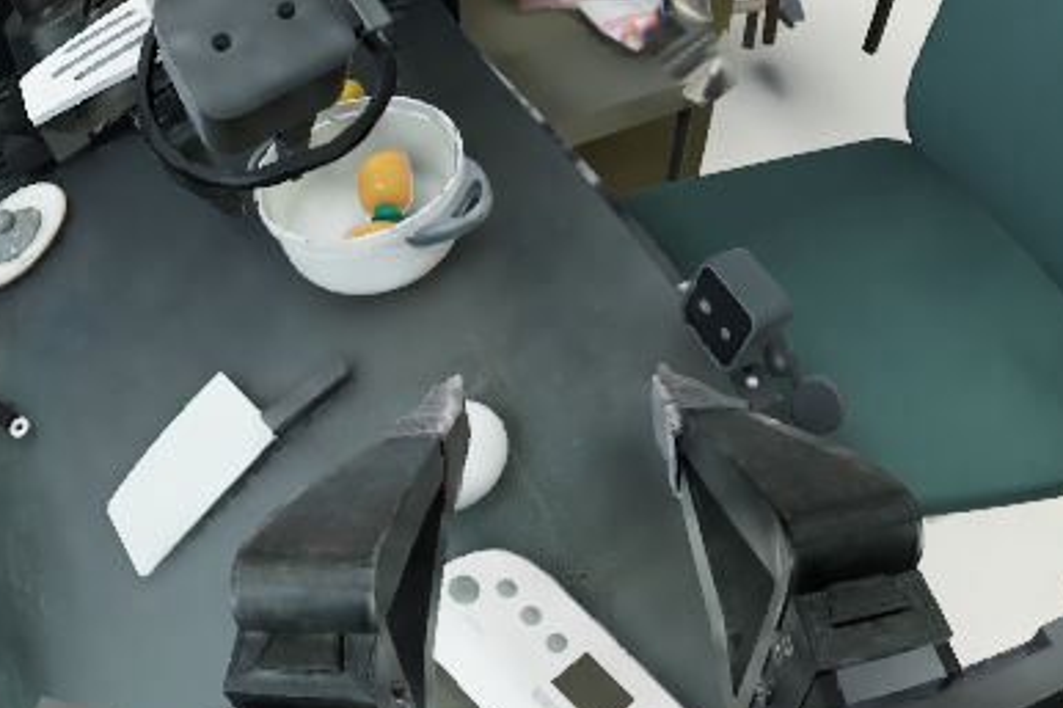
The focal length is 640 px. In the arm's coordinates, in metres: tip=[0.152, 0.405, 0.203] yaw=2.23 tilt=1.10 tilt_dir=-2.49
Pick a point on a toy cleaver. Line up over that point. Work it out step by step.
Toy cleaver: pixel (216, 420)
Where the gripper would land: (553, 540)
Offset right in the picture ≈ -0.166 m
Offset up in the picture ≈ 0.060 m
Picture right, in the arm's axes = (cos(yaw), sin(yaw)) = (cos(2.23), sin(2.23)) = (-0.612, 0.790)
Picture up, in the arm's axes = (-sin(yaw), cos(yaw)) = (-0.790, -0.612)
Move = offset right × picture right + offset up × picture up = -0.166 × (-0.612, 0.790) + 0.060 × (-0.790, -0.612) = (0.054, -0.168) m
Goal = tip + move = (0.152, 0.405) + (0.054, -0.168) = (0.206, 0.237) m
Length of the move = √(0.054² + (-0.168)²) = 0.176 m
Lined up before the move (within 0.02 m)? 0.176 ≥ 0.02, so no
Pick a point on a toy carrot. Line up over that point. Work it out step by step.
Toy carrot: pixel (373, 185)
Where the gripper would land: (553, 540)
Offset right in the picture ≈ -0.088 m
Offset up in the picture ≈ 0.191 m
Picture right, in the arm's axes = (cos(yaw), sin(yaw)) = (cos(2.23), sin(2.23)) = (-0.612, 0.790)
Picture up, in the arm's axes = (-sin(yaw), cos(yaw)) = (-0.790, -0.612)
Move = offset right × picture right + offset up × picture up = -0.088 × (-0.612, 0.790) + 0.191 × (-0.790, -0.612) = (-0.097, -0.186) m
Goal = tip + move = (0.152, 0.405) + (-0.097, -0.186) = (0.055, 0.219) m
Length of the move = √((-0.097)² + (-0.186)²) = 0.210 m
Lined up before the move (within 0.02 m)? 0.210 ≥ 0.02, so no
